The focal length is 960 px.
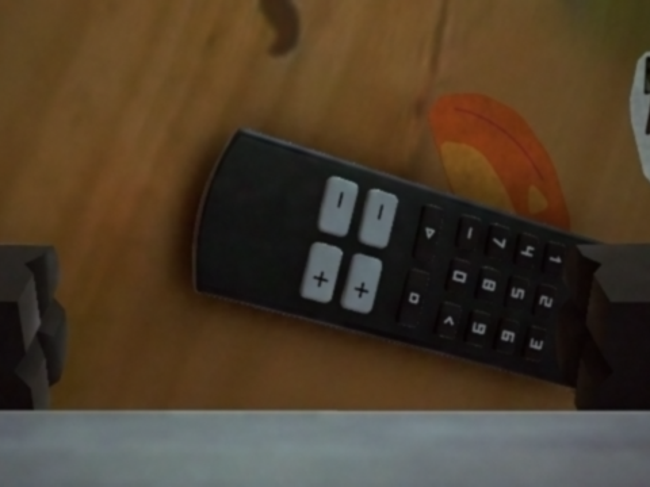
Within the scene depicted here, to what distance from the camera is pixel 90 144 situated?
20.7 cm

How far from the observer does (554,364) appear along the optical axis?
0.23 meters

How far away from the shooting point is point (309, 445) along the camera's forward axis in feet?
0.21

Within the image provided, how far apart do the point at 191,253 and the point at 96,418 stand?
14.8cm

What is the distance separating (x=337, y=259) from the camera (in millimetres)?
212

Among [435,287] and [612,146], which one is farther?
[612,146]

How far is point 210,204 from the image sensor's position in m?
0.20

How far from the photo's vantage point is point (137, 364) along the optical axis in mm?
211

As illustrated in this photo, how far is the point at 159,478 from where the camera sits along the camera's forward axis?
61mm

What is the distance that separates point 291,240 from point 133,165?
39 mm

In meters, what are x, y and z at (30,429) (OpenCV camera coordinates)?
(-0.021, 0.013, 0.067)

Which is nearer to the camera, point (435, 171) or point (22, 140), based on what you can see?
point (22, 140)

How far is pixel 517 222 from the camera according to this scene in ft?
0.76

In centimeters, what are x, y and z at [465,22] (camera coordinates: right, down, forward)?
(3.5, -5.6, 24.2)

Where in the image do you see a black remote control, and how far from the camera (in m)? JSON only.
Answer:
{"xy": [417, 286], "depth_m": 0.219}

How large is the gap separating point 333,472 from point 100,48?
16.4 centimetres

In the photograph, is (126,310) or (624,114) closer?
(126,310)
